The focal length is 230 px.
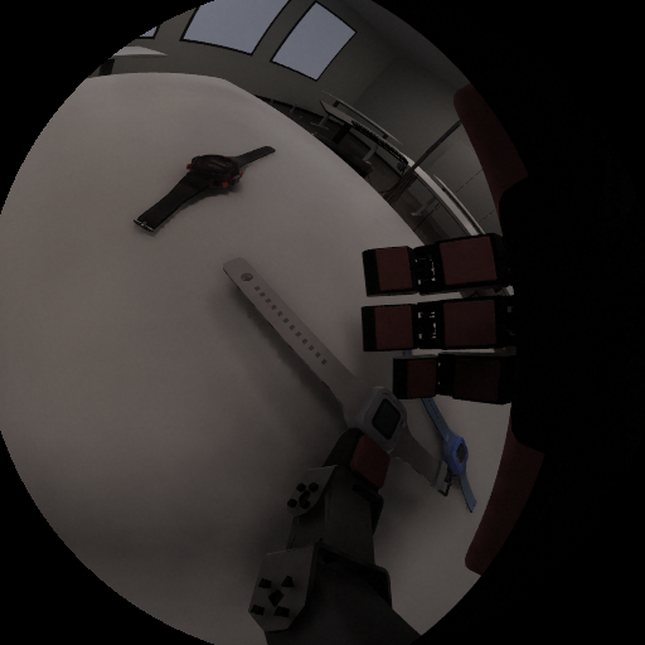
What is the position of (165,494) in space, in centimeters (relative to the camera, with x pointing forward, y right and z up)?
(7.1, -7.3, -8.0)

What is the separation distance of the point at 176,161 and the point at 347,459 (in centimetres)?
28.4

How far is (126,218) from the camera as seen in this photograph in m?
0.116

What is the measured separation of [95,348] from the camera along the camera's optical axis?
0.261 feet

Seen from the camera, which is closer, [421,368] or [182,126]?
[421,368]

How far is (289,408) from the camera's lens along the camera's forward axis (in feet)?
0.421

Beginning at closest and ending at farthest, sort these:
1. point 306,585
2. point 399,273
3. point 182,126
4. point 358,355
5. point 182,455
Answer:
point 306,585, point 182,455, point 399,273, point 358,355, point 182,126

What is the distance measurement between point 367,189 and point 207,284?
0.378 meters

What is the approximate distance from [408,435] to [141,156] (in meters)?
0.338

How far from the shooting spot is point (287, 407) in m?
0.128

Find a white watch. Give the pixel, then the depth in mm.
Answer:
[387,417], 121 mm

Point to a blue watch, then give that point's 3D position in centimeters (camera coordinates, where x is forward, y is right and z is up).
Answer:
[457, 447], at (17.8, 13.2, -12.2)

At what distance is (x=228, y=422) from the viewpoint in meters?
0.106

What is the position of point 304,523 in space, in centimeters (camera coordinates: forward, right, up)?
(6.4, -0.7, -7.4)

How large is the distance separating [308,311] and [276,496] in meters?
0.124

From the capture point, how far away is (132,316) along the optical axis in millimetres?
99

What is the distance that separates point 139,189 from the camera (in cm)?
13.0

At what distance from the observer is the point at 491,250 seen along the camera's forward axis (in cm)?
9.4

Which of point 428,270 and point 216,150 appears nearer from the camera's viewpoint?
point 428,270

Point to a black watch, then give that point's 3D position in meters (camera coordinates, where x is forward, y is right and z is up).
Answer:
(226, 166), at (0.178, -0.093, 0.150)
